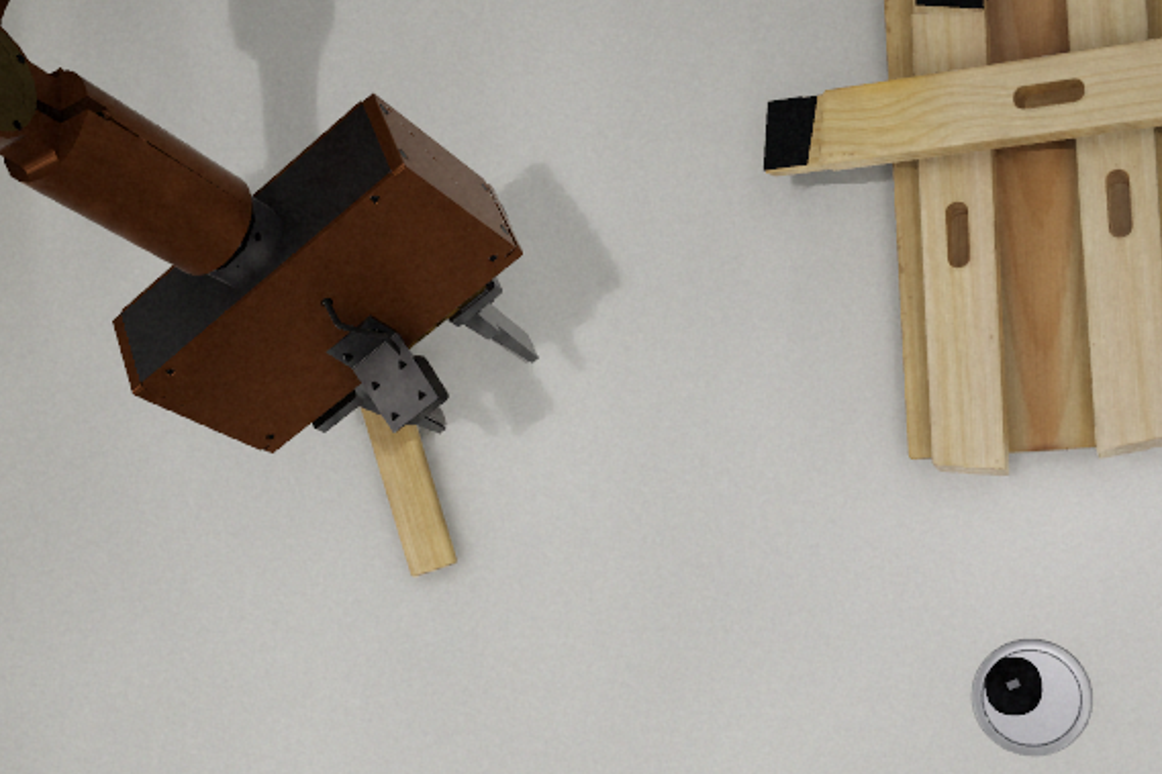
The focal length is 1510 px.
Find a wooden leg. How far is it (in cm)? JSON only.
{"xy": [977, 319], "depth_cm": 70.0}
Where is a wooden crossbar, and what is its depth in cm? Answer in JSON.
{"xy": [427, 534], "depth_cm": 84.3}
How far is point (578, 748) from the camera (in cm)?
83.2
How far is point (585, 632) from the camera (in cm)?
82.7
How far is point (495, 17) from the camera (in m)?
0.824
